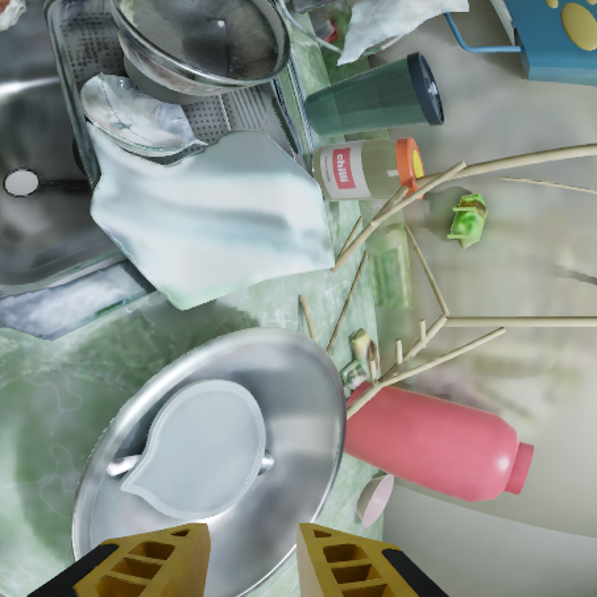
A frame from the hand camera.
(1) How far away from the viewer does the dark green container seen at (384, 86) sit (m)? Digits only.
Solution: 0.264
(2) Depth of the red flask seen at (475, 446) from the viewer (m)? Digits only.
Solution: 0.316
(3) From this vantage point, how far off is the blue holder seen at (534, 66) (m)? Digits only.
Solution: 0.178
